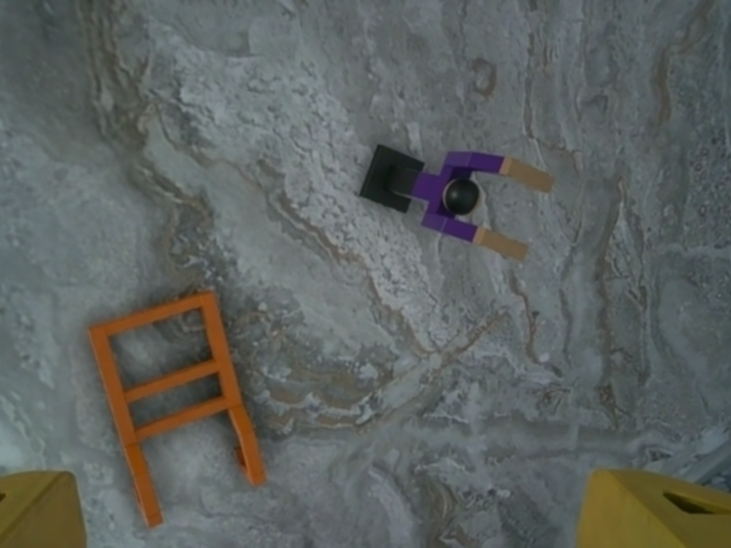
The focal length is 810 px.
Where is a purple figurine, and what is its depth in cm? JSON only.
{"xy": [394, 190], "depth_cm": 28.6}
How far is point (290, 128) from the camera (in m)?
0.28
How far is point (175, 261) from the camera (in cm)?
27.4
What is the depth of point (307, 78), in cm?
27.8
